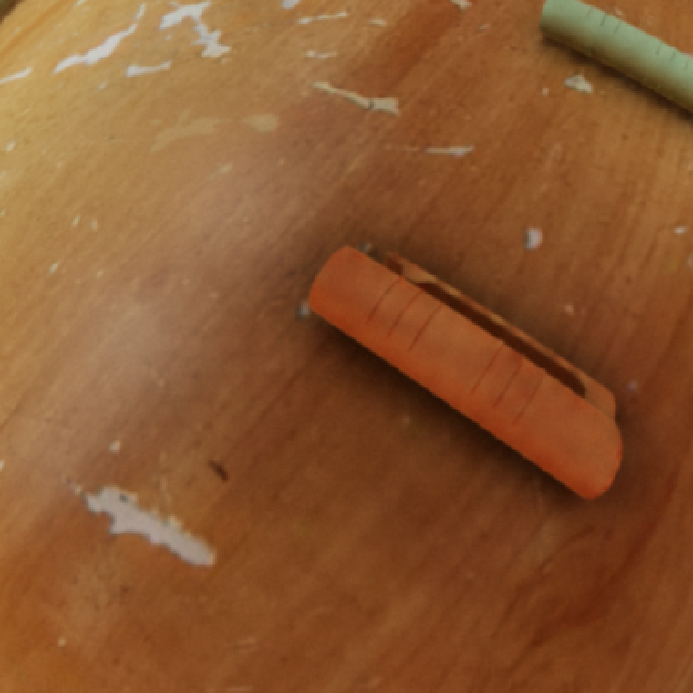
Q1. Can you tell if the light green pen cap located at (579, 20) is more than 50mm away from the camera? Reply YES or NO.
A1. YES

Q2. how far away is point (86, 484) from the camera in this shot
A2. 86mm

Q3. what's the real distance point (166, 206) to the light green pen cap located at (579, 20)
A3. 112mm

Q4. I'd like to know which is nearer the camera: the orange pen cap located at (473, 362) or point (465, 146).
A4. the orange pen cap located at (473, 362)

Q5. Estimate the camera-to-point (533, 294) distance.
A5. 90mm

